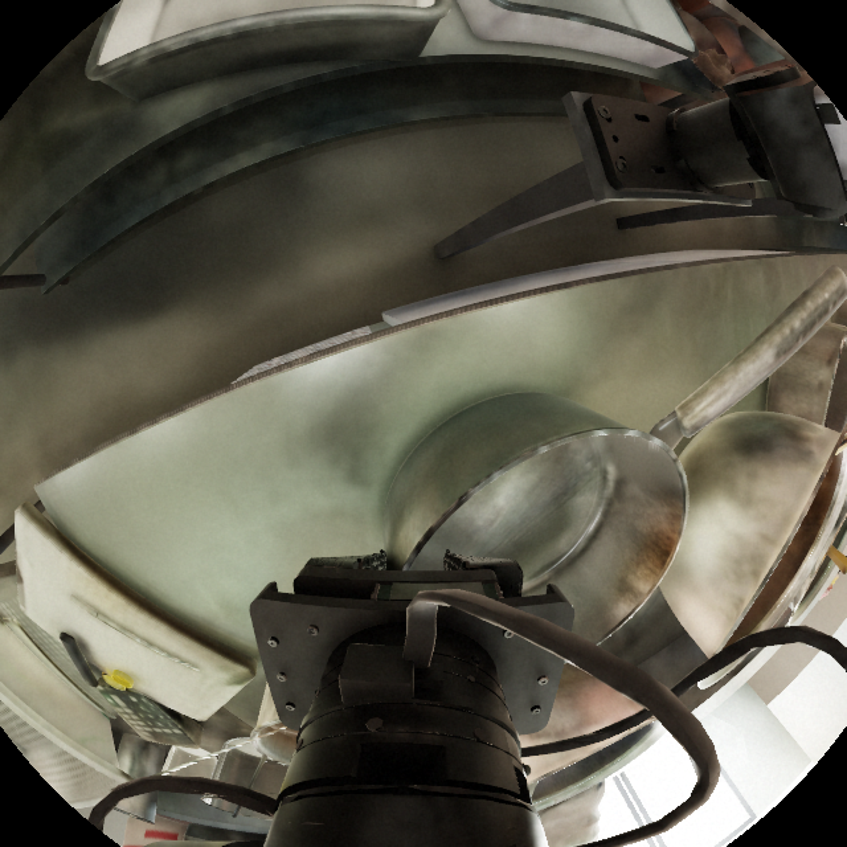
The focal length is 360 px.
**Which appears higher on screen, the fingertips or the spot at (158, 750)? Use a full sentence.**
In the photo, the fingertips appear higher than the spot at (158, 750).

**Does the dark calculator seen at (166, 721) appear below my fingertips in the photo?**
Yes.

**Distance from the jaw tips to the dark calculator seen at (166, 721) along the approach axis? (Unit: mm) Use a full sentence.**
To be level with the dark calculator seen at (166, 721), the gripper must still advance 45 millimetres.

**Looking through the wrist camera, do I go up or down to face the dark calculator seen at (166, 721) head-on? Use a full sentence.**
Aiming the end effector at the dark calculator seen at (166, 721) requires, in the camera image, a move down.

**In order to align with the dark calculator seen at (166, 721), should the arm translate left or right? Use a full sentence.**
To line up with the dark calculator seen at (166, 721), the gripper must shift left.

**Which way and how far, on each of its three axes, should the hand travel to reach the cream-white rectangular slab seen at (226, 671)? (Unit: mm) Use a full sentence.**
To land the fingertips on the cream-white rectangular slab seen at (226, 671), translate the gripper 176 millimetres left, 149 millimetres down and 37 millimetres forward.

